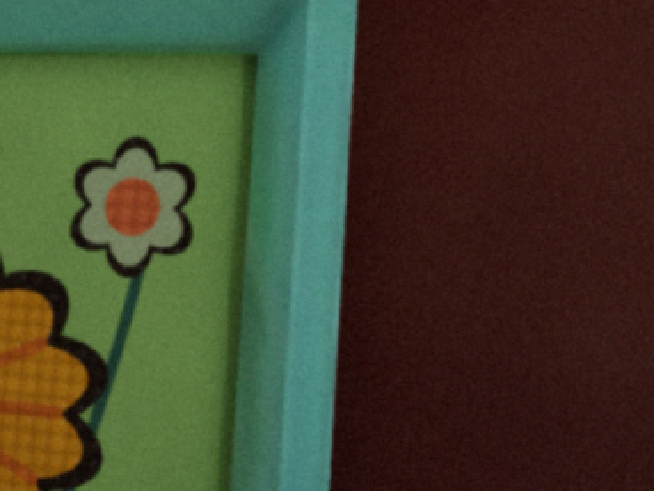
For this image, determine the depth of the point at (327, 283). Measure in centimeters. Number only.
9.0
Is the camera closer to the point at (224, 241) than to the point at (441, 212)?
Yep
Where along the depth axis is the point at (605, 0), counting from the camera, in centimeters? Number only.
15.2
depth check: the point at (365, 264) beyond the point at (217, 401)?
Yep
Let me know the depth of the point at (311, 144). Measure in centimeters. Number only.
9.1
